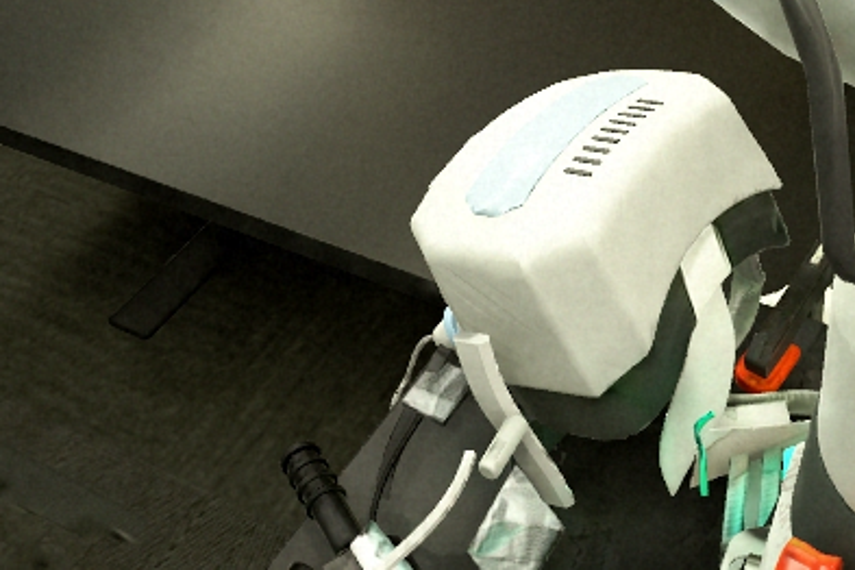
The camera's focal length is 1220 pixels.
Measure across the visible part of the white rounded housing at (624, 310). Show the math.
True span ≈ 20.8 cm
Edges: (561, 82), (676, 493)
Span in the image = √((676 − 561)² + (493 − 82)²) = 427 px
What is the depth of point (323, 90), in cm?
119.3
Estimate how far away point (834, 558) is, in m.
0.405
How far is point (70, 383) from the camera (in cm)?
188.2
